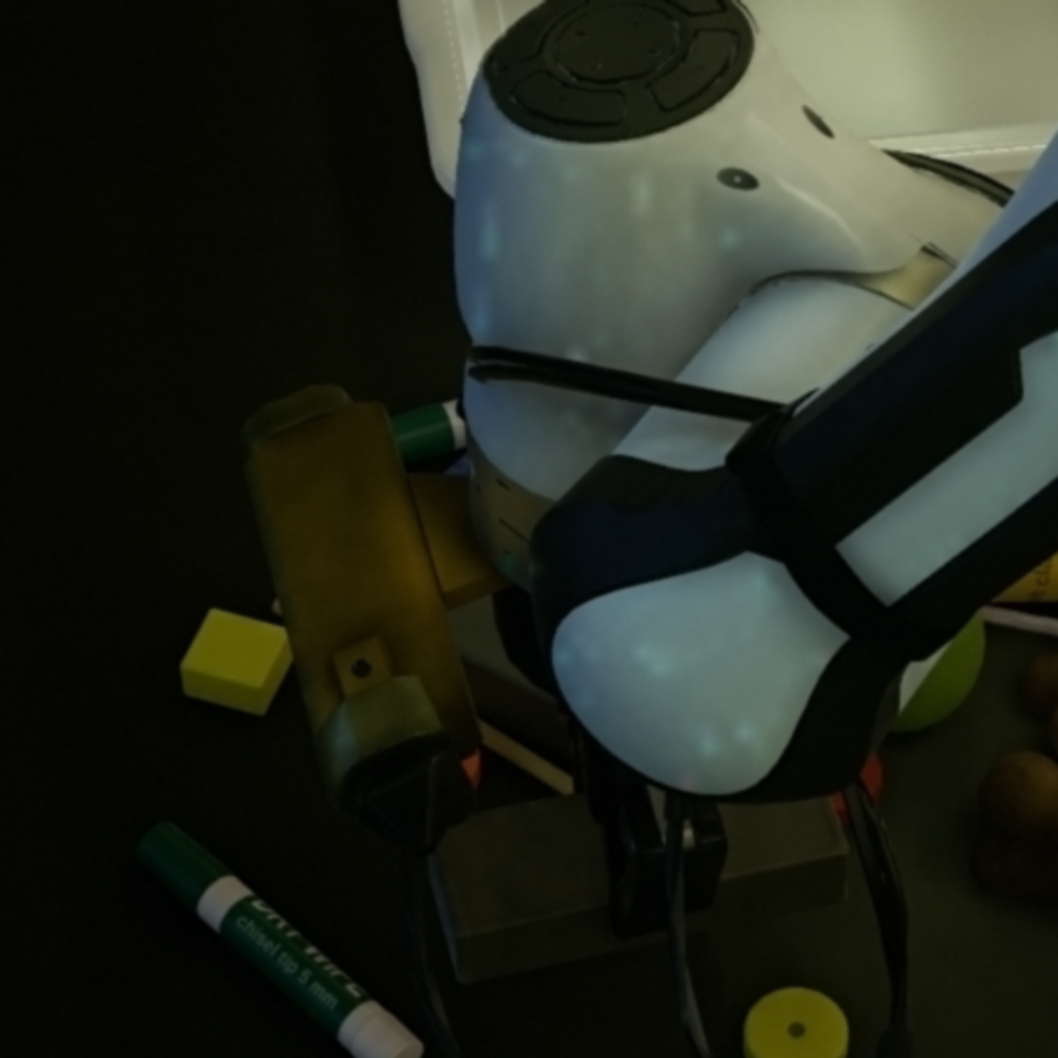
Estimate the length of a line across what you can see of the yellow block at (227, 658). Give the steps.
True size ≈ 3.5 cm
Edge pixels: (189, 648), (285, 675)
Apparent size = √((285 − 189)² + (675 − 648)²) = 100 px
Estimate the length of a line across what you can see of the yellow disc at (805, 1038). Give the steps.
True size ≈ 3.4 cm
Edge pixels: (743, 1038), (848, 1038)
Apparent size = 848 − 743 = 105 px
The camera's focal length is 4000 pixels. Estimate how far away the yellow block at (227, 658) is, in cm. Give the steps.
Distance = focal length × true size ÷ apparent size = 4000 × 3.5 ÷ 100 = 140.0 cm
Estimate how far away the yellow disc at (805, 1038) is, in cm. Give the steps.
Distance = focal length × true size ÷ apparent size = 4000 × 3.4 ÷ 105 = 129.5 cm
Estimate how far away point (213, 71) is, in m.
1.58
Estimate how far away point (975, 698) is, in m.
1.40
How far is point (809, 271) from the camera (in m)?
1.01
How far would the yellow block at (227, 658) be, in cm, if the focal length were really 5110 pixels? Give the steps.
Distance = focal length × true size ÷ apparent size = 5110 × 3.5 ÷ 100 = 178.8 cm
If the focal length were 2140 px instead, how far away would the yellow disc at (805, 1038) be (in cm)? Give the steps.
Distance = focal length × true size ÷ apparent size = 2140 × 3.4 ÷ 105 = 69.3 cm
